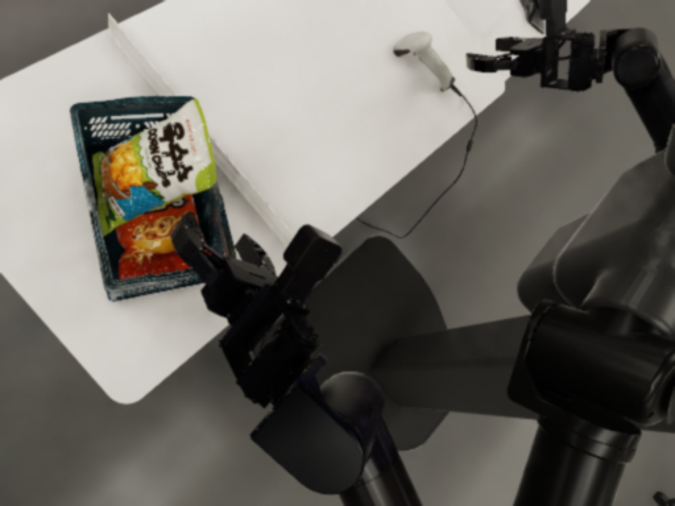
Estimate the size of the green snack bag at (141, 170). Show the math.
Real size ≈ 22.2 cm
Edge pixels: (97, 190), (209, 140)
Apparent size = √((209 - 97)² + (190 - 140)²) = 123 px
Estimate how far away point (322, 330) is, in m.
1.541
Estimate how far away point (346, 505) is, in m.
0.517
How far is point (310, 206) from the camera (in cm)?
108.7
